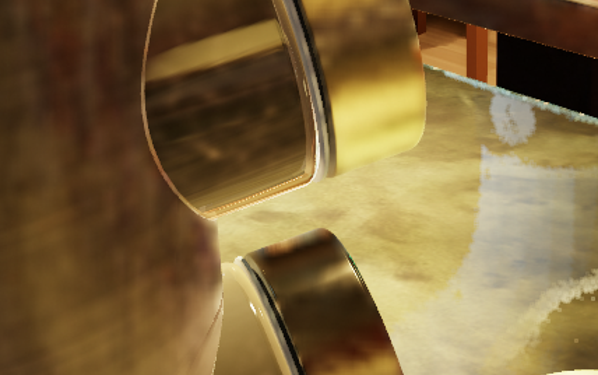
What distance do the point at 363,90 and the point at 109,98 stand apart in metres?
0.032

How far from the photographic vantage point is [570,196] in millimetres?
417

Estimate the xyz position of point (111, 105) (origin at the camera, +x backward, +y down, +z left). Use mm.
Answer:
(-147, -9, 20)

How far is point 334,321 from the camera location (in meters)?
0.182

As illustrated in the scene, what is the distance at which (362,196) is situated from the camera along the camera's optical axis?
0.425m

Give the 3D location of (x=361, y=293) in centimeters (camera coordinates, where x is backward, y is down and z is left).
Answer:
(-18.4, 1.4, -0.9)

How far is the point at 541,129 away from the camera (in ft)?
1.535

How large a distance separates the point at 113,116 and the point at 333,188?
0.286 m

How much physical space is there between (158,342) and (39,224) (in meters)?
0.025

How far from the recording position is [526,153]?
45.0cm

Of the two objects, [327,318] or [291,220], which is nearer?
[327,318]

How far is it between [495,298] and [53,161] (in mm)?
235

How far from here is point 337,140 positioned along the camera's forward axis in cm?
16.4

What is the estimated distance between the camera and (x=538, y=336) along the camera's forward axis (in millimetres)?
343

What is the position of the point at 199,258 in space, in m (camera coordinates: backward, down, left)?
(-0.168, 0.009, 0.012)

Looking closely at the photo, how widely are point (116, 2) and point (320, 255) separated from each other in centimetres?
5.9

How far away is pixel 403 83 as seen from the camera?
0.162m

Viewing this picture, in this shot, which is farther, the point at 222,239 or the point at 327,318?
the point at 222,239

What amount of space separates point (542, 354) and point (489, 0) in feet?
1.432

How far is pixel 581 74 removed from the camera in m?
0.811
